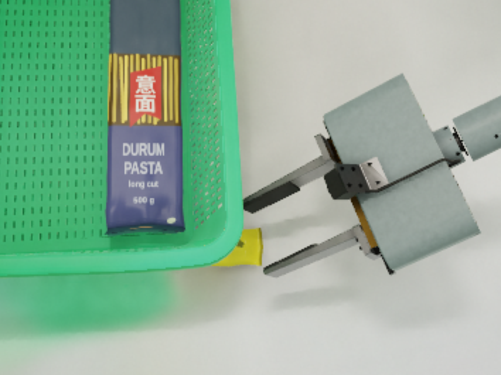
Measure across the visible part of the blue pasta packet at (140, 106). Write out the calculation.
Actual span ≈ 6.8 cm
Edge pixels: (107, 106), (180, 106)
Span in pixels = 180 - 107 = 73 px
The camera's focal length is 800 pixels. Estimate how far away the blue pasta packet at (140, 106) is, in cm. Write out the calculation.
Depth = focal length · actual span / span in pixels = 800 · 6.8 / 73 = 74.5 cm
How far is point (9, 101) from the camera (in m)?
0.767
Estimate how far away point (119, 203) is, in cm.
71.8
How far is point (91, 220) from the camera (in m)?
0.746
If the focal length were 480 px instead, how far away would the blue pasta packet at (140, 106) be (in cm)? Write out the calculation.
Depth = focal length · actual span / span in pixels = 480 · 6.8 / 73 = 44.7 cm
